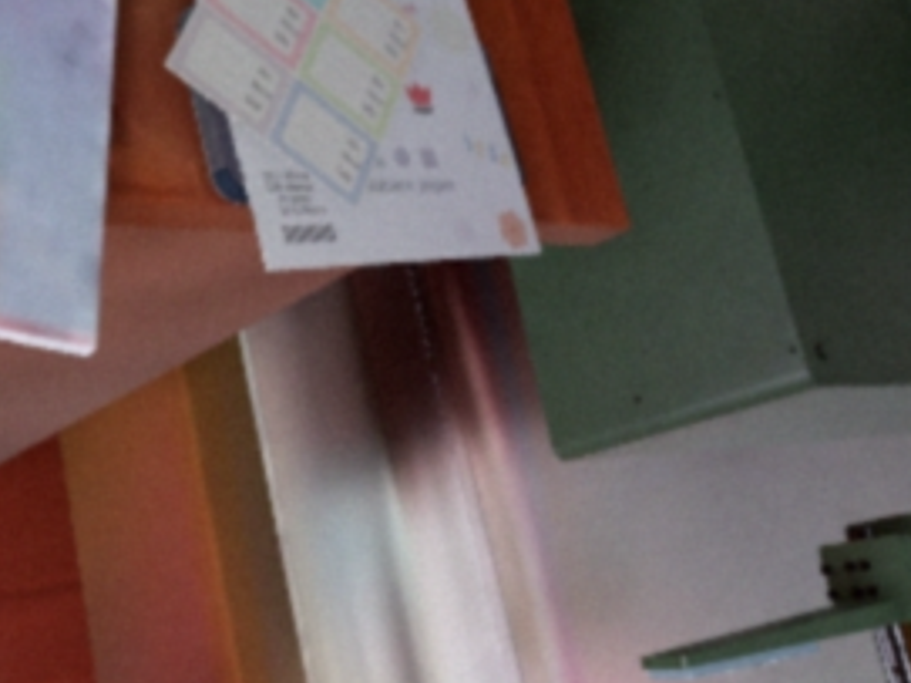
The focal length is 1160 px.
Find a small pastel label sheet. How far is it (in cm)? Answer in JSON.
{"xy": [310, 65], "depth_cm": 44.5}
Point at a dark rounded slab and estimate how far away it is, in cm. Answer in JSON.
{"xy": [223, 153], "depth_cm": 41.0}
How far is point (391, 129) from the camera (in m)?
0.464
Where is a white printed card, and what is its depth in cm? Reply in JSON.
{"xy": [482, 203], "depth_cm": 48.4}
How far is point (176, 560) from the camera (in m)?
0.987
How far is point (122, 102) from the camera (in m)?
0.404
